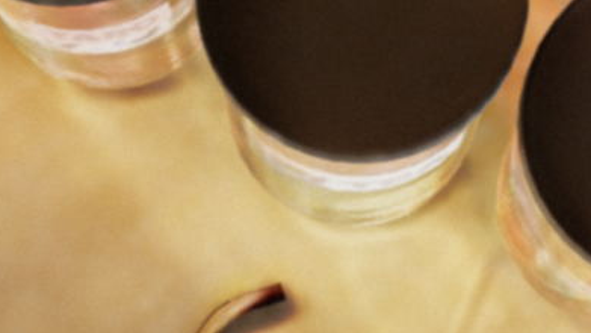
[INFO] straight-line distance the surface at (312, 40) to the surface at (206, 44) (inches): 1.2
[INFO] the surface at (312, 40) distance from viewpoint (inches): 28.6
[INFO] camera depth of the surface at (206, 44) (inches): 28.6
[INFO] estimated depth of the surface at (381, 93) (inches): 28.5
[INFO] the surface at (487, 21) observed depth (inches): 28.6
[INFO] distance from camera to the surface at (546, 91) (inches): 28.5
